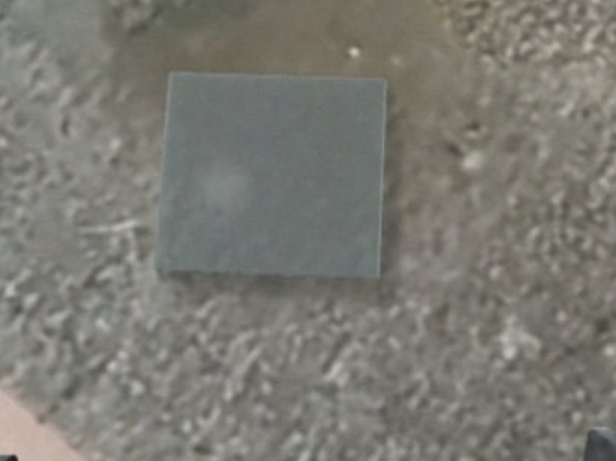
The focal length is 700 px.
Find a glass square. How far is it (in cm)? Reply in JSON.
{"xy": [292, 143], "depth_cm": 21.3}
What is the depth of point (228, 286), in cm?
21.4
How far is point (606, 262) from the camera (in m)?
0.213
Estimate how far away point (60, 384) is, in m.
0.212
